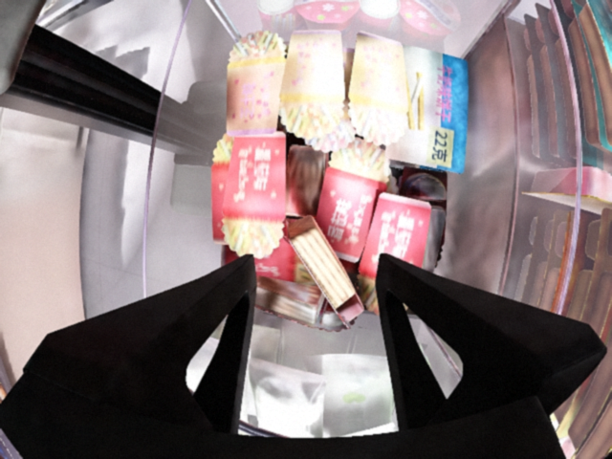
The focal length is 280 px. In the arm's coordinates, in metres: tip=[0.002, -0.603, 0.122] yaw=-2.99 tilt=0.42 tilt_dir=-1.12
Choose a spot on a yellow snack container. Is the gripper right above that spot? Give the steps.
Yellow snack container: pixel (251, 108)
Spot straight below the gripper: (332, 232)
Error right in the picture ≈ -0.071 m
Error up in the picture ≈ 0.113 m
Picture right, in the arm's axes = (cos(yaw), sin(yaw)) = (cos(-2.99), sin(-2.99)) = (-0.989, -0.151)
Picture up, in the arm's axes = (-sin(yaw), cos(yaw)) = (0.151, -0.989)
Move = error right × picture right + error up × picture up = -0.071 × (-0.989, -0.151) + 0.113 × (0.151, -0.989) = (0.087, -0.101) m
Target = tip + move = (0.002, -0.603) + (0.087, -0.101) = (0.089, -0.704) m
Length of the move = √(0.087² + (-0.101)²) = 0.133 m
Lined up (within 0.02 m)? 0.133 ≥ 0.02, so no
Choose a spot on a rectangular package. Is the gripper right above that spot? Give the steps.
Rectangular package: pixel (436, 144)
Spot straight below the gripper: (332, 232)
Error right in the picture ≈ 0.095 m
Error up in the picture ≈ 0.082 m
Picture right, in the arm's axes = (cos(yaw), sin(yaw)) = (cos(-2.99), sin(-2.99)) = (-0.989, -0.151)
Picture up, in the arm's axes = (-sin(yaw), cos(yaw)) = (0.151, -0.989)
Move = error right × picture right + error up × picture up = 0.095 × (-0.989, -0.151) + 0.082 × (0.151, -0.989) = (-0.082, -0.095) m
Target = tip + move = (0.002, -0.603) + (-0.082, -0.095) = (-0.080, -0.698) m
Length of the move = √((-0.082)² + (-0.095)²) = 0.125 m
Lined up (within 0.02 m)? 0.125 ≥ 0.02, so no
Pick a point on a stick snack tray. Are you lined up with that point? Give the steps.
Stick snack tray: pixel (322, 267)
Spot straight below the gripper: (332, 232)
Error right in the picture ≈ -0.005 m
Error up in the picture ≈ -0.022 m
Picture right, in the arm's axes = (cos(yaw), sin(yaw)) = (cos(-2.99), sin(-2.99)) = (-0.989, -0.151)
Picture up, in the arm's axes = (-sin(yaw), cos(yaw)) = (0.151, -0.989)
Move = error right × picture right + error up × picture up = -0.005 × (-0.989, -0.151) + (-0.022) × (0.151, -0.989) = (0.002, 0.023) m
Target = tip + move = (0.002, -0.603) + (0.002, 0.023) = (0.004, -0.580) m
Length of the move = √(0.002² + 0.023²) = 0.023 m
Lined up (within 0.02 m)? 0.023 ≥ 0.02, so no
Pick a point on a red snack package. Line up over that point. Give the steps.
Red snack package: pixel (259, 178)
Spot straight below the gripper: (332, 232)
Error right in the picture ≈ -0.061 m
Error up in the picture ≈ 0.048 m
Picture right, in the arm's axes = (cos(yaw), sin(yaw)) = (cos(-2.99), sin(-2.99)) = (-0.989, -0.151)
Picture up, in the arm's axes = (-sin(yaw), cos(yaw)) = (0.151, -0.989)
Move = error right × picture right + error up × picture up = -0.061 × (-0.989, -0.151) + 0.048 × (0.151, -0.989) = (0.068, -0.038) m
Target = tip + move = (0.002, -0.603) + (0.068, -0.038) = (0.070, -0.641) m
Length of the move = √(0.068² + (-0.038)²) = 0.078 m
Lined up already (within 0.02 m)? 0.078 ≥ 0.02, so no
